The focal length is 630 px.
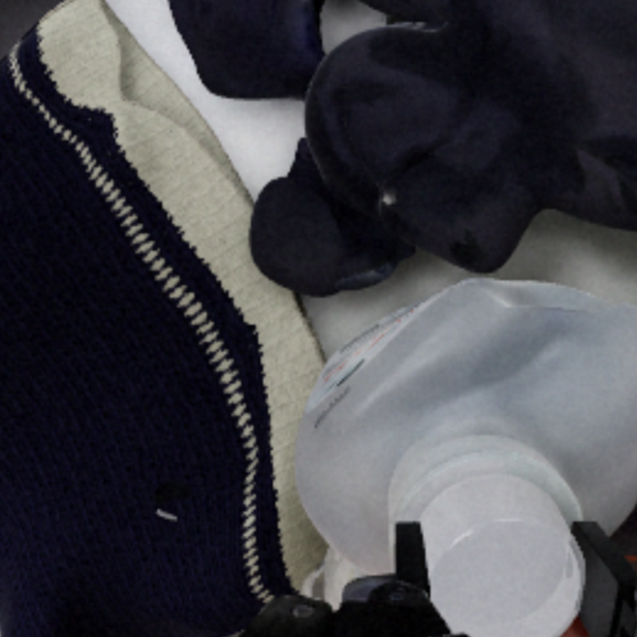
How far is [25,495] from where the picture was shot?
1.395 ft

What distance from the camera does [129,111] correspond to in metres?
0.434

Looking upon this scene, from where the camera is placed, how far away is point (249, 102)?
1.437 feet

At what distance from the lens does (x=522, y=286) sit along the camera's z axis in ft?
1.169

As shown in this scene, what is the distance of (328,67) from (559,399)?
0.258m

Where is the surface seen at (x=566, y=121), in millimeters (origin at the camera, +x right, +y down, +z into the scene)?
(130, -114, 322)

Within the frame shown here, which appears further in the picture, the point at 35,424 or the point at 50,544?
the point at 35,424

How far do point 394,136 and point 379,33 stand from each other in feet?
0.254

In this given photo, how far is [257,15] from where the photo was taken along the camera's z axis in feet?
1.301

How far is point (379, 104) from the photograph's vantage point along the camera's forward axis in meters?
0.336

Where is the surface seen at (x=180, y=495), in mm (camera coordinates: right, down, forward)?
(-98, 119, 422)

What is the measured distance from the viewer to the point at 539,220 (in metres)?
0.423

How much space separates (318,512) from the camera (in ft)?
0.826

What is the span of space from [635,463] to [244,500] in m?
0.280

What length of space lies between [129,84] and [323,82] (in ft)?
0.542

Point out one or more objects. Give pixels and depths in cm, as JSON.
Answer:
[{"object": "white laundry detergent jug", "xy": [411, 439], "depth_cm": 20.7}, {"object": "dark navy garment", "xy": [606, 102], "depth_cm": 31.5}, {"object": "navy cloth", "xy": [28, 483], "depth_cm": 42.9}]
